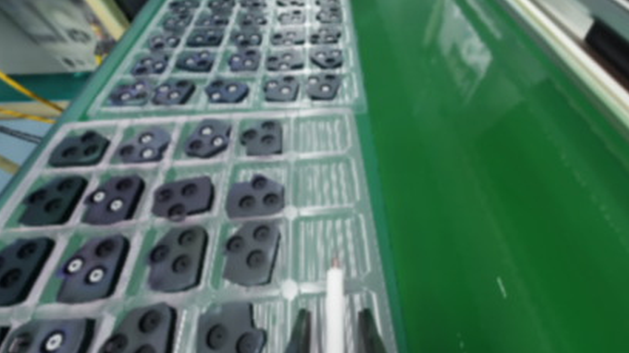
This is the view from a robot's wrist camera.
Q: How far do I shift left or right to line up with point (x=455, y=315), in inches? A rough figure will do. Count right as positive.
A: 3
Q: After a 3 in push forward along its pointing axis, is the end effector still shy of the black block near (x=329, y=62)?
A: Yes.
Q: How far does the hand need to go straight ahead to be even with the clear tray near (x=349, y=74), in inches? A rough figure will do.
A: 6
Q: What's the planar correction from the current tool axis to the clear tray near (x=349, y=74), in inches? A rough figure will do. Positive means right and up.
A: 1, 9
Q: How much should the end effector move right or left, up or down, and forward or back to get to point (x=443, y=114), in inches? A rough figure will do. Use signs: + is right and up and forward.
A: 5, 6, 5
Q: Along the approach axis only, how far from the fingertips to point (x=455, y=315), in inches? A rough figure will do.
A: 1
